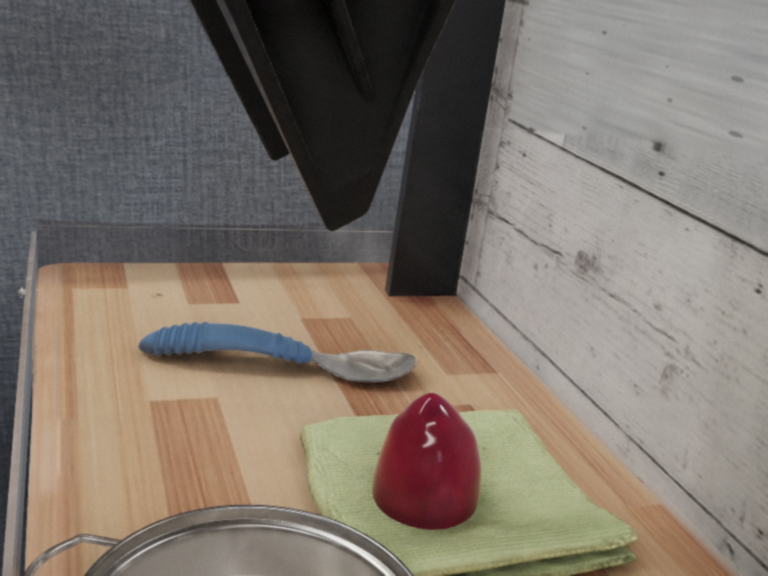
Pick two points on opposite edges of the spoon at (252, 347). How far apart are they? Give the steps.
Real size ≈ 13.2 cm
Endpoints: (149, 334), (412, 368)
Apparent size = √((412 − 149)² + (368 − 334)²) = 265 px
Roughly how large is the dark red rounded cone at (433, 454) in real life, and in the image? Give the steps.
Real size ≈ 4.8 cm
Endpoints: (416, 527), (447, 401)
Apparent size = √((447 − 416)² + (527 − 401)²) = 130 px
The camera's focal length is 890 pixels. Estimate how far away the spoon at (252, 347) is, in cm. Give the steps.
Depth = focal length × real size / apparent size = 890 × 13.2 / 265 = 44.3 cm
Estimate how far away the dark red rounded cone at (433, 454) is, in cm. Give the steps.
Depth = focal length × real size / apparent size = 890 × 4.8 / 130 = 32.9 cm
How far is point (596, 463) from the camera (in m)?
0.401
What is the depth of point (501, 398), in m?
0.448
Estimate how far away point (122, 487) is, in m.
0.341
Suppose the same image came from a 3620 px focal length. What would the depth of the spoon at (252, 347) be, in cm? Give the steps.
Depth = focal length × real size / apparent size = 3620 × 13.2 / 265 = 180.3 cm
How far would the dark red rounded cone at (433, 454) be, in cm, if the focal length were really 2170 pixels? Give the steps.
Depth = focal length × real size / apparent size = 2170 × 4.8 / 130 = 80.1 cm
